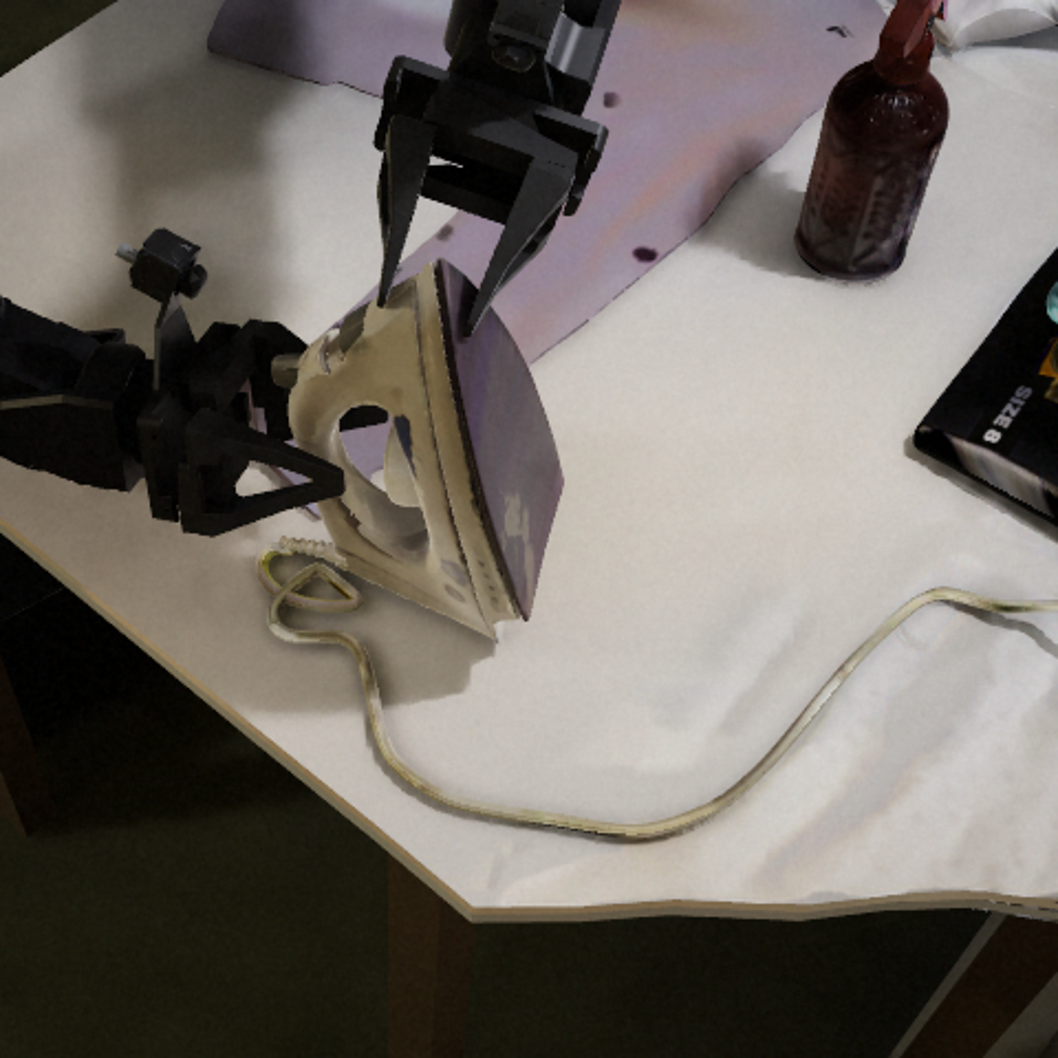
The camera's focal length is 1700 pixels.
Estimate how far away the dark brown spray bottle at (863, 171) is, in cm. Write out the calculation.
Real size ≈ 7.0 cm
Opposite edges: (813, 159), (927, 187)
Apparent size = sqrt((927 - 813)^2 + (187 - 159)^2) = 117 px
Depth = focal length * real size / apparent size = 1700 * 7.0 / 117 = 101.7 cm
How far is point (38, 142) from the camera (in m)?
1.167
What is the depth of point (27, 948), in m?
1.662
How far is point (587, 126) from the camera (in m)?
0.752
